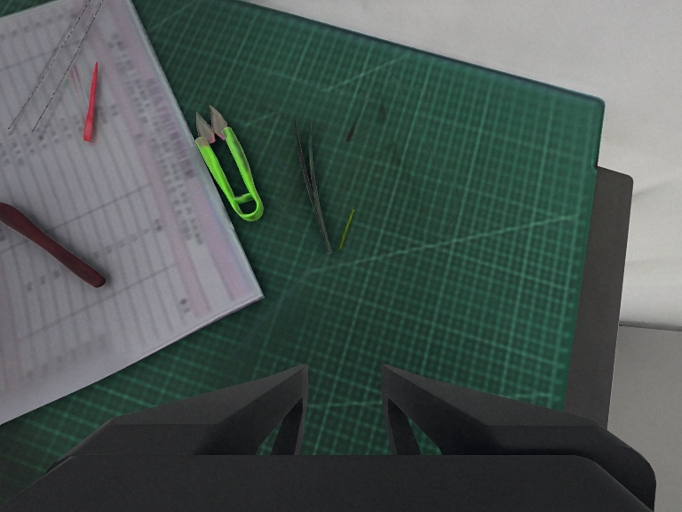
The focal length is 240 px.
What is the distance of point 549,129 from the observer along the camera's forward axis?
187 mm

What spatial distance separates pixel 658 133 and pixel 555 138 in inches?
4.42

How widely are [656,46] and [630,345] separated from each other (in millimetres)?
931

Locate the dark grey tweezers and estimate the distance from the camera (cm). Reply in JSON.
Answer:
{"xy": [325, 236], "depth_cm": 16.3}

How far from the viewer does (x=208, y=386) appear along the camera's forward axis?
0.500 ft

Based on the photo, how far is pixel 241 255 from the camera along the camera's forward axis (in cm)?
16.2

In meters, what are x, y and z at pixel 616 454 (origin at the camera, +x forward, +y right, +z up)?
(0.031, 0.036, -0.026)

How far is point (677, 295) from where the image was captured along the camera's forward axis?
0.483m

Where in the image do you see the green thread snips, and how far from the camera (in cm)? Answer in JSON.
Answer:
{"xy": [214, 168], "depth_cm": 16.8}

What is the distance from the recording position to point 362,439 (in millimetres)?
147

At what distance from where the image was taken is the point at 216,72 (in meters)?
0.194

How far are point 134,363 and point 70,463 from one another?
165 mm

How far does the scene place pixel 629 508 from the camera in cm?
2.4

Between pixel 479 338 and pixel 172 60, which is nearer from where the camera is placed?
pixel 479 338

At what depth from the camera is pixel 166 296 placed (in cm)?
15.7

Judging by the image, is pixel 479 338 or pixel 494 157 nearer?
pixel 479 338

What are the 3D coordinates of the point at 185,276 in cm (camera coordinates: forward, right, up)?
(16.0, -10.2, -1.3)

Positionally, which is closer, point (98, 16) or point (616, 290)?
point (616, 290)

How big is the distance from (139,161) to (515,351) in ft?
0.955
